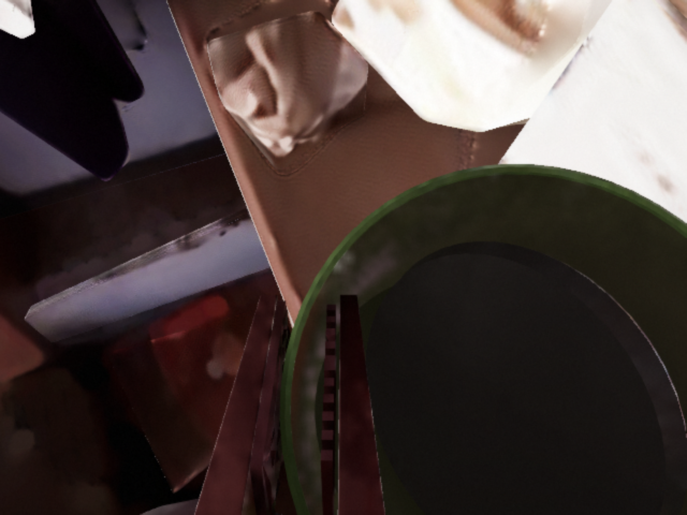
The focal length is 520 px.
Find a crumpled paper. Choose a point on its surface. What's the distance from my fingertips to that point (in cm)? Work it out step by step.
Where the fingertips would meet: at (310, 332), depth ≈ 12.6 cm
Crumpled paper: at (302, 60), depth ≈ 27.5 cm
Ahead = object depth − fingertip depth = 27.5 − 12.6 = 14.9 cm
Right of the fingertips ≈ -1.4 cm
Down from the fingertips ≈ -12.2 cm
Total distance = √(ahead² + right² + down²) = √(14.9² + (-1.4)² + (-12.2)²) = 19.3 cm
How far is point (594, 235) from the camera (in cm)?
13.6
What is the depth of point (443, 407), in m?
0.149
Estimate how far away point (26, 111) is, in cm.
48.5
